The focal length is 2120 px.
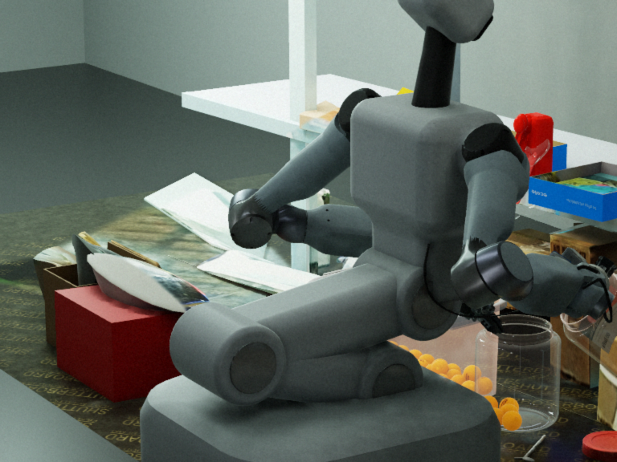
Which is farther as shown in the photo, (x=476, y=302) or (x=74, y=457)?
(x=74, y=457)

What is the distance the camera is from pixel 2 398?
485.1 cm

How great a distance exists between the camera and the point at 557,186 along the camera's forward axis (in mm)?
4758

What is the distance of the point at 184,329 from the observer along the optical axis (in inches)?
156.70

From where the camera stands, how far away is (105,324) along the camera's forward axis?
4793 mm

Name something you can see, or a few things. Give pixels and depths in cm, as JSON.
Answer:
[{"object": "white flat sheet", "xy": [235, 263], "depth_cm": 583.2}]

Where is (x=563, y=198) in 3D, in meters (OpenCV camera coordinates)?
(0.571, -0.073, 4.752)

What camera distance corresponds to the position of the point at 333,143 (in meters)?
4.275

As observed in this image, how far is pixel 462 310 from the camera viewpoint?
4.373 metres

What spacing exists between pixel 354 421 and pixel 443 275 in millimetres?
348

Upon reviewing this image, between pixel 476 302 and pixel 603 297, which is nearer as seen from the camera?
pixel 476 302

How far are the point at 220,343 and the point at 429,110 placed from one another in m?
0.610

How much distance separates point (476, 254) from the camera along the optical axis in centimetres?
364.5

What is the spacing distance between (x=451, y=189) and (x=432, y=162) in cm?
6.7

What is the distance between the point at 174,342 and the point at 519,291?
27.79 inches

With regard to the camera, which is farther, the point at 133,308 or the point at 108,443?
the point at 133,308

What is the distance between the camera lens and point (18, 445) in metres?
4.560

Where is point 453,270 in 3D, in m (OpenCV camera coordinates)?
(0.250, 0.069, 3.665)
